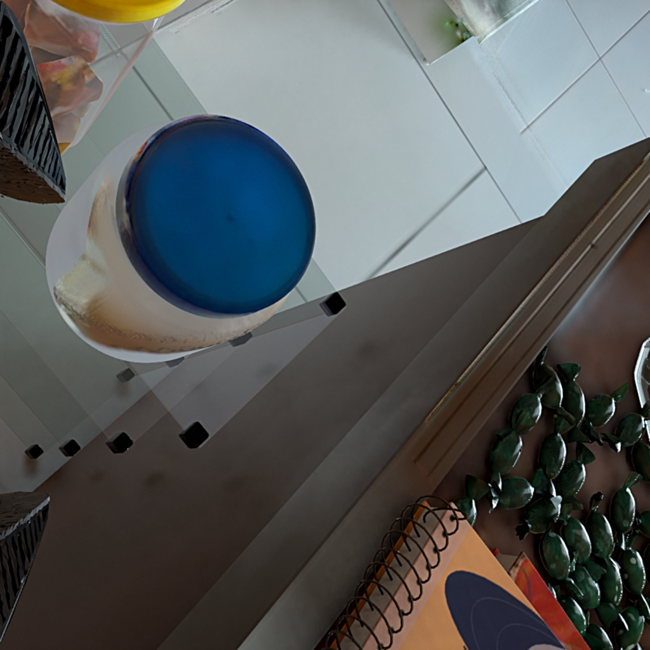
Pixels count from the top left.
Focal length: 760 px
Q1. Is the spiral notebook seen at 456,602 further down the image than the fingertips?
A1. Yes

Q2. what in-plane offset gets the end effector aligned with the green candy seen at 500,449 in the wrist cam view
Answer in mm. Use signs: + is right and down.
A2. +140, +51

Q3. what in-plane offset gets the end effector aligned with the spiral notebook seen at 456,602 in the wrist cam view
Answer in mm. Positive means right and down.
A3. +112, +111

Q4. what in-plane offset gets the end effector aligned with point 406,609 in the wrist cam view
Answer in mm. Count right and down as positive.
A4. +89, +110

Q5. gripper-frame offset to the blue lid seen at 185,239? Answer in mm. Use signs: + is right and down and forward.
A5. -32, -64, +221

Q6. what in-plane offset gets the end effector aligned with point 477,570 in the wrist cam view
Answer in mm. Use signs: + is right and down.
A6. +122, +100

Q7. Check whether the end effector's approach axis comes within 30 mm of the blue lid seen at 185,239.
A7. No

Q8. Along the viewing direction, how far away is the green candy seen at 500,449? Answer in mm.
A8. 413

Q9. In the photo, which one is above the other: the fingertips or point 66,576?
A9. The fingertips

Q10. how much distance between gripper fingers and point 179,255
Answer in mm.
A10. 227

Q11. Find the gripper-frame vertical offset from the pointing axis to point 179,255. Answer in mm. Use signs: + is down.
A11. -55

